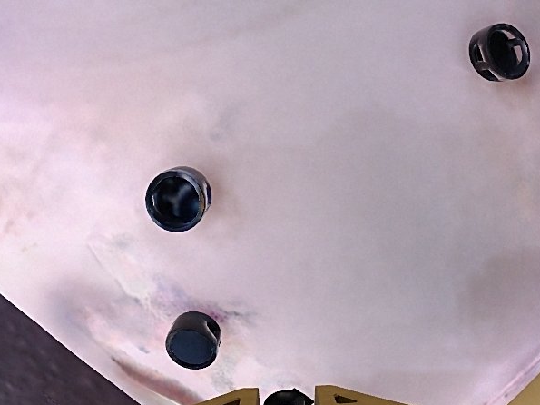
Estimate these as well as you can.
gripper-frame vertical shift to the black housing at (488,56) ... up 8.9 centimetres
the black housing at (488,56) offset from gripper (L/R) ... right 5.3 centimetres
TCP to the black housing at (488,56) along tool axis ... 1.7 centimetres
